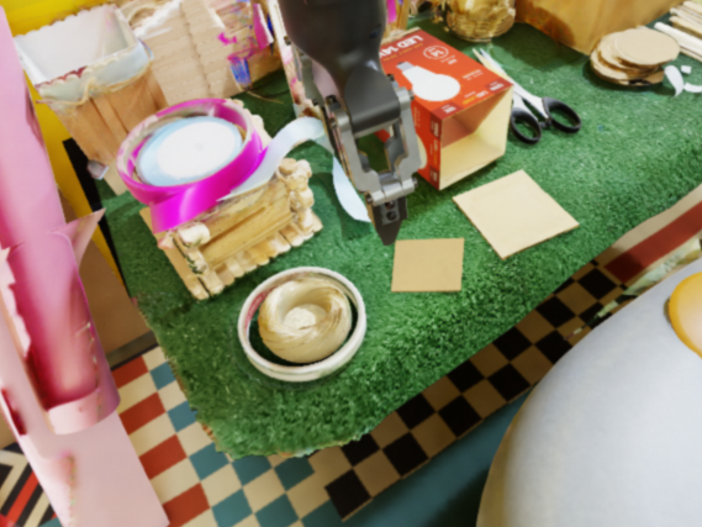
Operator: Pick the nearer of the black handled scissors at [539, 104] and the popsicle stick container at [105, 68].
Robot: The popsicle stick container
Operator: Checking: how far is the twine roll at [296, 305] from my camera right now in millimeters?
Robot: 405 mm
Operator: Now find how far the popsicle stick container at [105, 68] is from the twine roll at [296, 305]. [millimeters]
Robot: 238 mm
